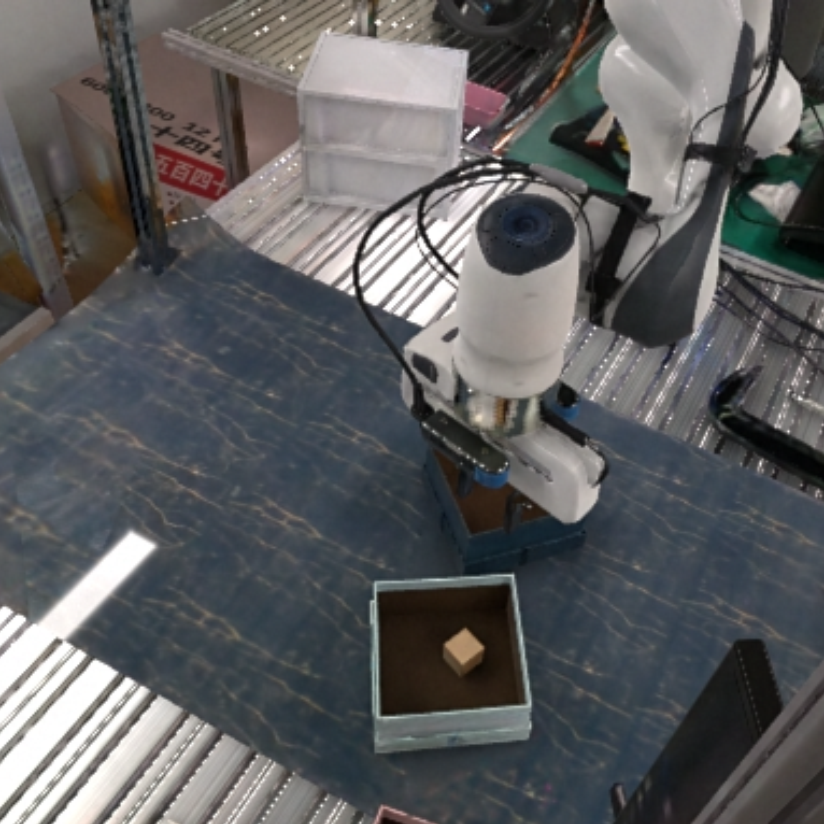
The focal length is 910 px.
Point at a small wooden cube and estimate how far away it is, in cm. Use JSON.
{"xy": [463, 661], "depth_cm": 92.8}
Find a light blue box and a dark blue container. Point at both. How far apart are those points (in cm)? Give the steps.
Light blue box: at (405, 644), depth ≈ 96.5 cm
Dark blue container: at (444, 526), depth ≈ 105.1 cm
Gap across the image ≈ 11.9 cm
Depth gap = 105.1 - 96.5 = 8.6 cm
Total distance = √(gap across the image² + depth gap²) = √(11.9² + 8.6²) = 14.7 cm
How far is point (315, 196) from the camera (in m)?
1.45
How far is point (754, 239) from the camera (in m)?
1.61
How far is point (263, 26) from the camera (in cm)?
190.1
